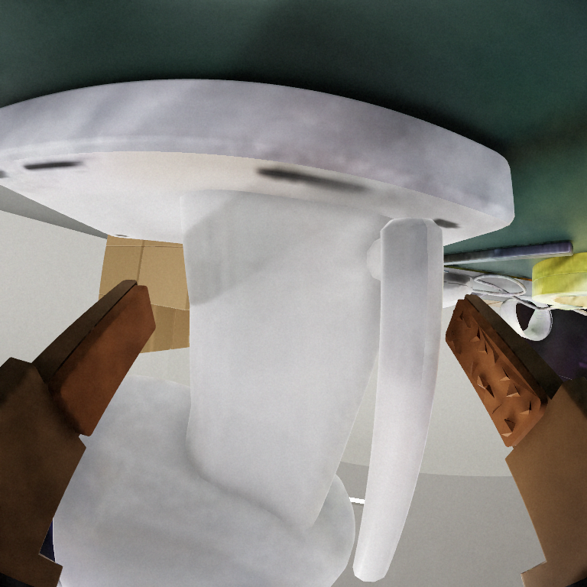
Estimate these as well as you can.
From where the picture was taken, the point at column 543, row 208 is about 71 mm away.
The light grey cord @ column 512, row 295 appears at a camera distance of 208 mm.
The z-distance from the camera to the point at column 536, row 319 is 279 mm.
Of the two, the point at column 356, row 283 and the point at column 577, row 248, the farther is the point at column 577, row 248.
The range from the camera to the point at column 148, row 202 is 71 mm.
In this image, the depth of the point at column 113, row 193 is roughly 64 mm.
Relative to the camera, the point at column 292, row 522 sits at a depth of 62 mm.
